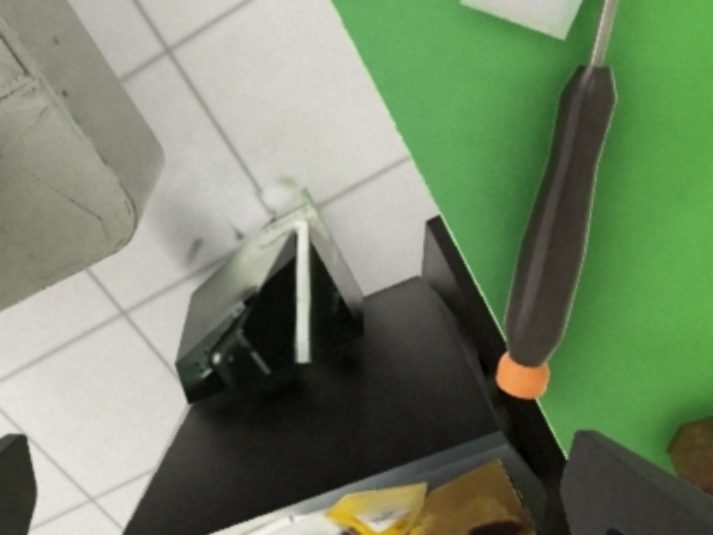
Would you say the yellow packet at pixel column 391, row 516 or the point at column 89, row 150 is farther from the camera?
point at column 89, row 150
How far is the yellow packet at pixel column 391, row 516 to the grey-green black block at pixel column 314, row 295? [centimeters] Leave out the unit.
33.8
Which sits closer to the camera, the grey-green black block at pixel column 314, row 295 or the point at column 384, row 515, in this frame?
point at column 384, row 515
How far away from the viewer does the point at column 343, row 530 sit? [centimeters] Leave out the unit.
53.2
